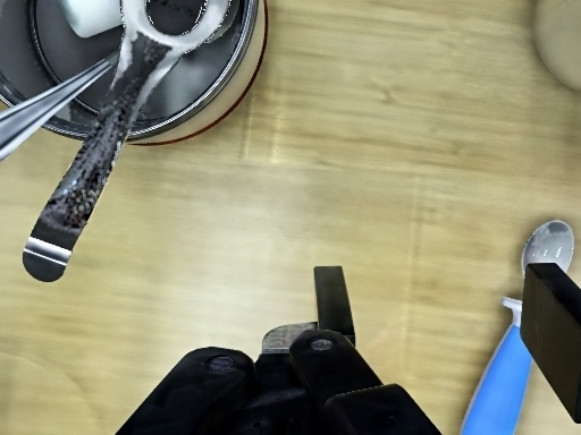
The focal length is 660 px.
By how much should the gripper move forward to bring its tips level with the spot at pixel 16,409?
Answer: The forward distance from the fingertips along the approach axis to the spot at pixel 16,409 is 13.4 cm.
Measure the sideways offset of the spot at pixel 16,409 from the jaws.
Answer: The off-center distance of the spot at pixel 16,409 from the gripper centerline is 18.1 cm to the left.
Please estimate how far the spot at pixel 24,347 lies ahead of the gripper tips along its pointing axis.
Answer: The axial distance from the jaws to the spot at pixel 24,347 is 14.2 cm.
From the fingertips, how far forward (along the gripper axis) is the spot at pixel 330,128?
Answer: Along where the gripper points, the separation between its tips and the spot at pixel 330,128 is 17.1 cm.
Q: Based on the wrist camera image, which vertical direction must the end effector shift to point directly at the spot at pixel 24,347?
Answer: For the fingers to point right at the spot at pixel 24,347, the wrist-cam view says move down.
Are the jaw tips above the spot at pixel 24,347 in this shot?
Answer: Yes.
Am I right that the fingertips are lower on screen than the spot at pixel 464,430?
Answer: No.
